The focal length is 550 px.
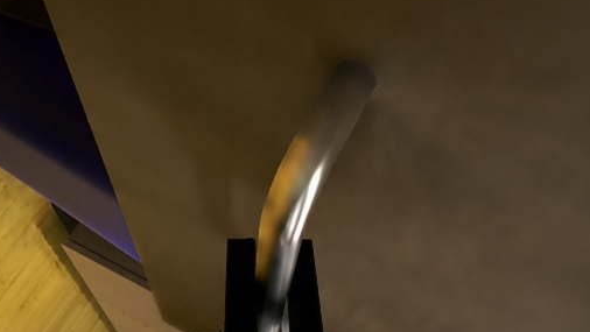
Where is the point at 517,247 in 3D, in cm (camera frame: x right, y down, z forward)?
(4.7, 1.8, 12.2)

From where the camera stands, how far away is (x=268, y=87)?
11.7 centimetres

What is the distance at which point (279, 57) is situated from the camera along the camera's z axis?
0.109 meters

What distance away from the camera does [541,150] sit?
0.323 ft

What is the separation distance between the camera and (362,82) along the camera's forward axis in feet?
0.325

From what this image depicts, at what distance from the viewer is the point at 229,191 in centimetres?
16.1

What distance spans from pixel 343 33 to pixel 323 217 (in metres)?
0.062

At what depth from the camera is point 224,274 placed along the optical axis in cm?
21.8

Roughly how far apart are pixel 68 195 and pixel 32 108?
0.181m

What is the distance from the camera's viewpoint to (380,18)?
0.092 m

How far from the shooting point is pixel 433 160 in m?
0.112

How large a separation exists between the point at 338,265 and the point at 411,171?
57 mm

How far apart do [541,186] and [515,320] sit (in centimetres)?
5.5

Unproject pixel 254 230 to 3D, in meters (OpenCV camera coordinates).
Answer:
(-0.013, 0.020, 0.173)

